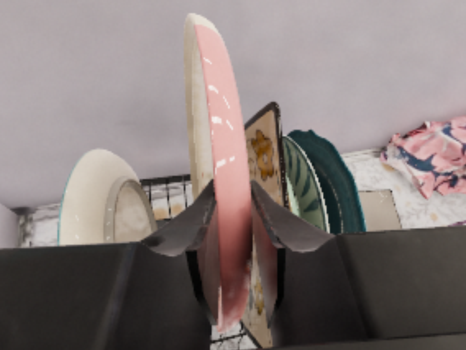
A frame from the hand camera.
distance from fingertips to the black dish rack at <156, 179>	11 inches
